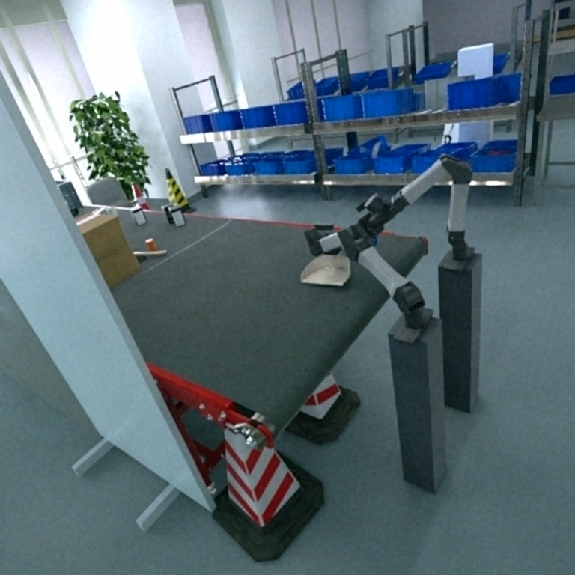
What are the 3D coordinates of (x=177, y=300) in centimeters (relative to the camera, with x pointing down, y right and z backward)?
(6.4, -54.0, -210.4)

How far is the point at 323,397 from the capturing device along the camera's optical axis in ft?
7.25

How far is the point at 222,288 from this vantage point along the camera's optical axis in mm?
2113

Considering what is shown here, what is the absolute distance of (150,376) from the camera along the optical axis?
152.0cm

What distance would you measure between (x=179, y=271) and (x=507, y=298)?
213.1 centimetres

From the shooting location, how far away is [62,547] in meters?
1.98

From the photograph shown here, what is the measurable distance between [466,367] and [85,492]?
2.02 meters

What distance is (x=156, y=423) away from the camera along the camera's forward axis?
5.548 ft

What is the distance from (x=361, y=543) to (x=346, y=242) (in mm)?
1210

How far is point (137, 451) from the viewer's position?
2134mm

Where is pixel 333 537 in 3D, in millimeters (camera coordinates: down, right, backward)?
(1033, 190, -1769)

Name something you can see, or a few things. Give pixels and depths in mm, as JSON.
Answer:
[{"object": "cone", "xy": [256, 510], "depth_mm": 1762}, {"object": "beige dustpan", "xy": [336, 272], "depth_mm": 1984}]

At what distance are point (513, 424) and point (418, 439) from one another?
65.4 centimetres

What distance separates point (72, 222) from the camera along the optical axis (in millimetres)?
1217

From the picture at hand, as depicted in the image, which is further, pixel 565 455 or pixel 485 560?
pixel 565 455

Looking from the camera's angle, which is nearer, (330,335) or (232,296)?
(330,335)

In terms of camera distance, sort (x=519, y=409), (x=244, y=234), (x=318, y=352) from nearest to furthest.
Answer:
(x=318, y=352), (x=519, y=409), (x=244, y=234)

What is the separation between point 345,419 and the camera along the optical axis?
2.24m
